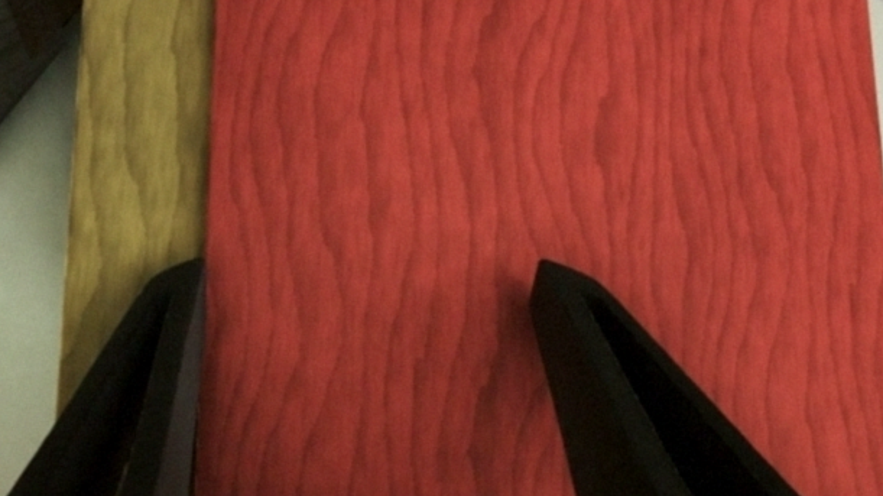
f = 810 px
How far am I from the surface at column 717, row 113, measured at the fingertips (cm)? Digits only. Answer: 7.4
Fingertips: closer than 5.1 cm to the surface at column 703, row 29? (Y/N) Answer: N
